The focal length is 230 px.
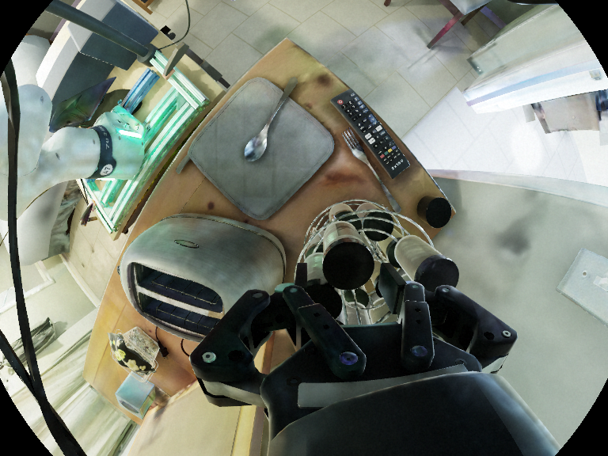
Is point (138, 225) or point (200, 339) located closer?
point (200, 339)

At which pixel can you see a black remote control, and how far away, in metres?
(364, 122), 0.354 metres

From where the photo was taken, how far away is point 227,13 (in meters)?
1.02

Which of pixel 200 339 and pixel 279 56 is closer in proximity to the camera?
pixel 200 339

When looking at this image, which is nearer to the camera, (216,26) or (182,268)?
(182,268)

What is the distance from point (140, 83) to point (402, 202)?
2.425ft

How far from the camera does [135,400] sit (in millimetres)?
500

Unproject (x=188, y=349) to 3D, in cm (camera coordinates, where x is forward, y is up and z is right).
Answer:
(53.0, -33.5, -31.8)

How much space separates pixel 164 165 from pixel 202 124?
269mm

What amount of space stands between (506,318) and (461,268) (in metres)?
0.14

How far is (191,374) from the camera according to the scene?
0.56 m

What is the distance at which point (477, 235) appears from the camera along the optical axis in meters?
0.35

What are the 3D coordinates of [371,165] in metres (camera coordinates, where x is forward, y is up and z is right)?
(0.398, 0.113, 0.122)

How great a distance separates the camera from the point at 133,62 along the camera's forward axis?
45.7 cm

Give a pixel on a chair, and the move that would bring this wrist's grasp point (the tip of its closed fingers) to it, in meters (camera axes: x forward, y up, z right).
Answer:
[457, 14], offset (0.447, 1.083, 0.728)

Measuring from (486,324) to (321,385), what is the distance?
0.264 feet

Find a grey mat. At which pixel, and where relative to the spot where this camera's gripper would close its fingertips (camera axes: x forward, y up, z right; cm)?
(262, 189), offset (23.5, 10.2, -10.3)

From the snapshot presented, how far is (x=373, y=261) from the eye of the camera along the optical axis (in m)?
0.19

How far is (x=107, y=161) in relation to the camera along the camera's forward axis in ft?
1.20

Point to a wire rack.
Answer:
(377, 218)

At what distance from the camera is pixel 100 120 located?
0.38 m

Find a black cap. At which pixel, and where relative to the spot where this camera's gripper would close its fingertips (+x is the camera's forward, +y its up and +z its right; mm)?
(431, 204), offset (196, 75, 193)
